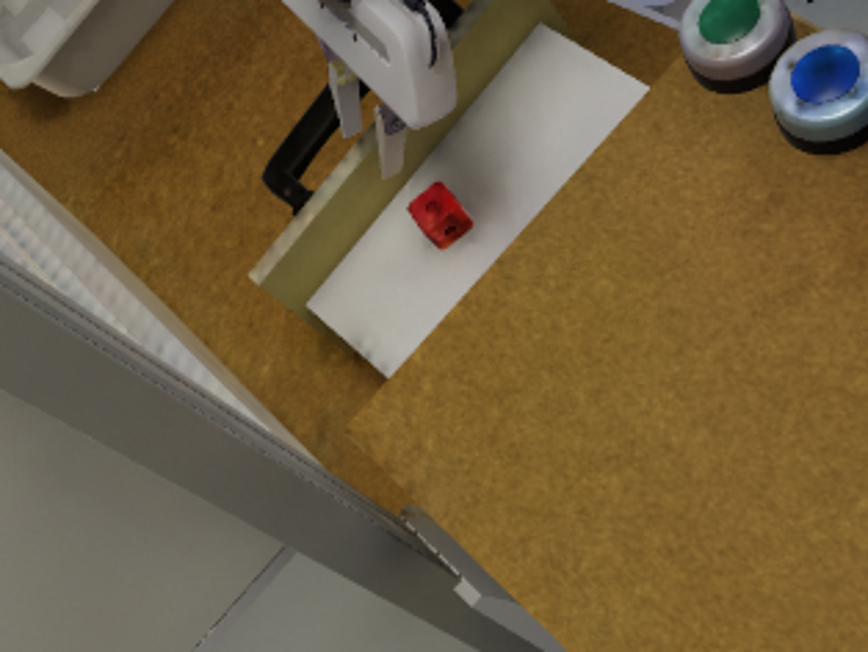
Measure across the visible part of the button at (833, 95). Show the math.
True size ≈ 7.7 cm
Opposite edges: (812, 33), (851, 148)
Size in the image = √((851 - 812)² + (148 - 33)²) = 121 px
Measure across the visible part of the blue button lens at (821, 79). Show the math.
True size ≈ 4.1 cm
Opposite edges: (801, 99), (851, 50)
Size in the image = √((851 - 801)² + (99 - 50)²) = 70 px
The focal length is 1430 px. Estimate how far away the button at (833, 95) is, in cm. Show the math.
Distance = focal length · true size / size in the image = 1430 · 7.7 / 121 = 91.0 cm
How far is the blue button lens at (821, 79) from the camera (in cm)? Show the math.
Distance = focal length · true size / size in the image = 1430 · 4.1 / 70 = 83.8 cm
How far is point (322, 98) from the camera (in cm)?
121.9
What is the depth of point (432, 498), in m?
0.966
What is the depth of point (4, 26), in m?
1.705
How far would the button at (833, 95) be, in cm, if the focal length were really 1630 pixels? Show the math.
Distance = focal length · true size / size in the image = 1630 · 7.7 / 121 = 103.7 cm
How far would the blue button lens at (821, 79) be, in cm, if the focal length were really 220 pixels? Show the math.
Distance = focal length · true size / size in the image = 220 · 4.1 / 70 = 12.9 cm
